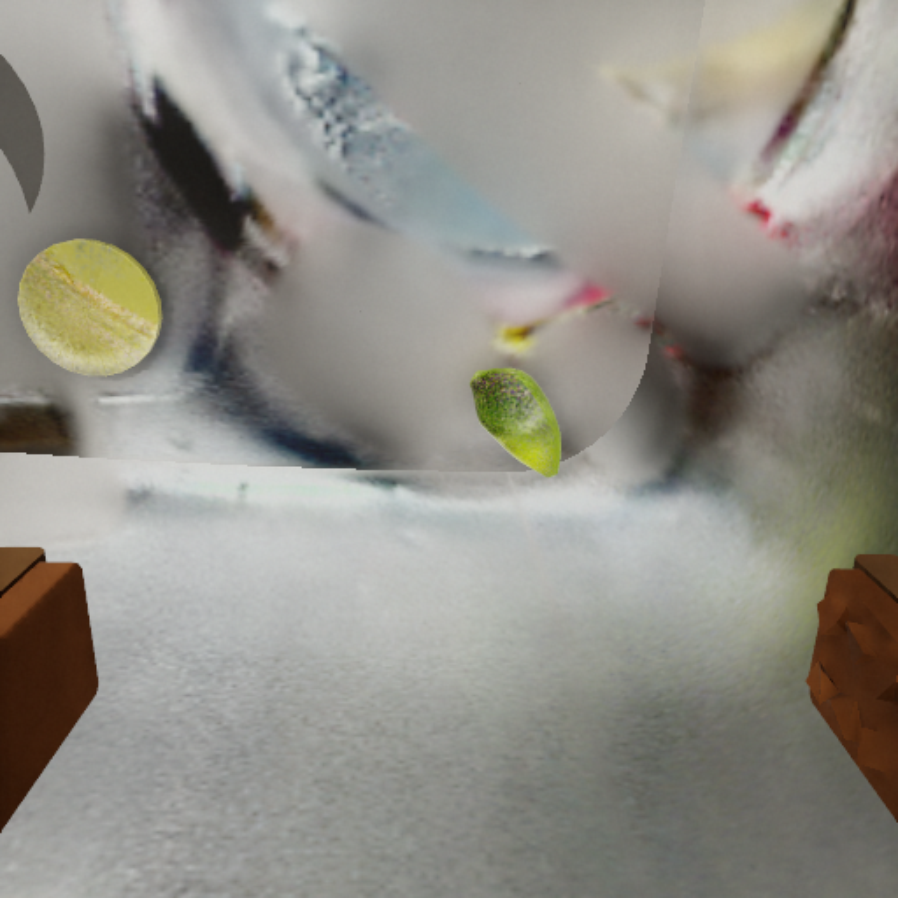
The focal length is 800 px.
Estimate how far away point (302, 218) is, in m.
0.250
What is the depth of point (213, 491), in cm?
27.9
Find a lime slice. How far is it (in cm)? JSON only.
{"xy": [99, 328], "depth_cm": 25.1}
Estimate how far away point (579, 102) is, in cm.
23.3
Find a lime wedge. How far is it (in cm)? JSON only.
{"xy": [534, 416], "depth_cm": 25.0}
